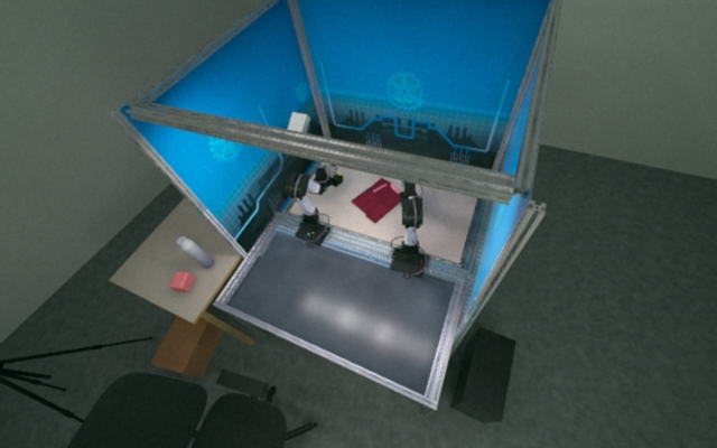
[request] More than 2.4 metres between the camera and the pinkish-red block at (179, 281)? Yes or no?
[reply] No
[request] How far is the shirt at (384, 201) from where the picture was taken?
[reply] 1.90 metres.
[request] Can you see whether the point at (584, 276) or the flask at (198, 258) is farther from the camera?
[reply] Probably the point at (584, 276).
[request] How far does the point at (310, 215) lie from the point of view of this shot?
[reply] The camera is 1.70 metres from the point at (310, 215).
[request] From where this photo was taken, how far away is the point at (215, 195)?
[reply] Estimated at 1.46 metres.
